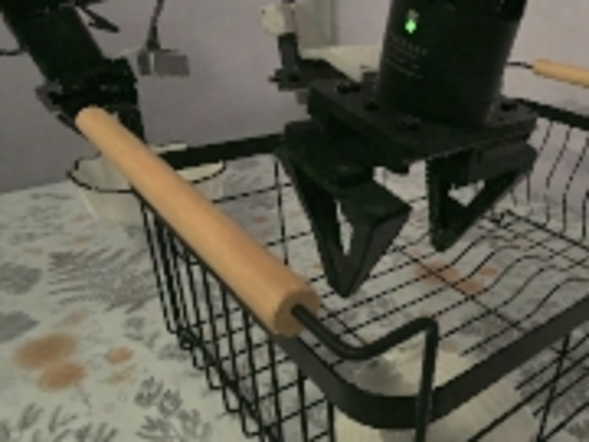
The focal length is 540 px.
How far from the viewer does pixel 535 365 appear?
0.407 m

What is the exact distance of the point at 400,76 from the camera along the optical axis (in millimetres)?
221

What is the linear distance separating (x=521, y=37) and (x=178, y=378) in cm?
56.3

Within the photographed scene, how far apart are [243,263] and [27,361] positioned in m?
0.349

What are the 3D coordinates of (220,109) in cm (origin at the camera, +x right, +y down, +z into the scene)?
(-9.4, -17.7, 92.6)

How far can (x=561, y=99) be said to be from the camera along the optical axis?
2.056ft

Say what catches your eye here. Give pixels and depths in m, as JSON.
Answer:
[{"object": "black wire dish rack", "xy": [269, 286], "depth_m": 0.185}]

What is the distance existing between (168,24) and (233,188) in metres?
0.258

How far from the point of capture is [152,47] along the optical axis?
653mm

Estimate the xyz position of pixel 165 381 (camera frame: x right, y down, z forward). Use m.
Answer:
(-0.084, 0.120, 0.448)

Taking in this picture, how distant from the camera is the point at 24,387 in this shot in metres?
0.461

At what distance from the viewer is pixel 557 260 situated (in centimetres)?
54.8

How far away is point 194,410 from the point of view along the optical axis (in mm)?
416

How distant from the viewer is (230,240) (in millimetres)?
213
